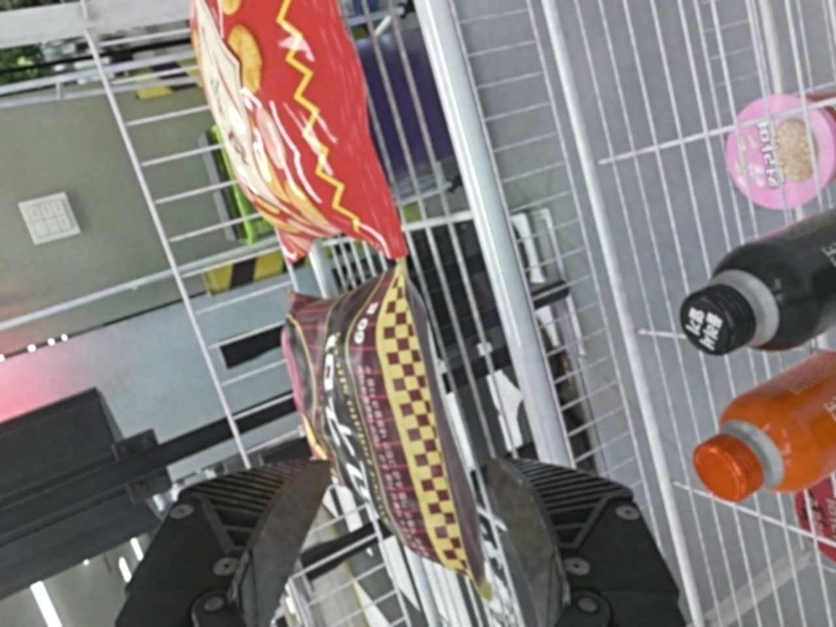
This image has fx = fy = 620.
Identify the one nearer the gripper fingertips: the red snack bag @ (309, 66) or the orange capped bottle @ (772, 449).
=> The red snack bag.
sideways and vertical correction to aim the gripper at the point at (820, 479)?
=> Right 0.239 m, then down 0.094 m.
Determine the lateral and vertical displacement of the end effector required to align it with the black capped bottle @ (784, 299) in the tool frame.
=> Right 0.194 m, then up 0.018 m.
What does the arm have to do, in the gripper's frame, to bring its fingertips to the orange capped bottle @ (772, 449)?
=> Right 0.207 m, then down 0.073 m, then forward 0.132 m.
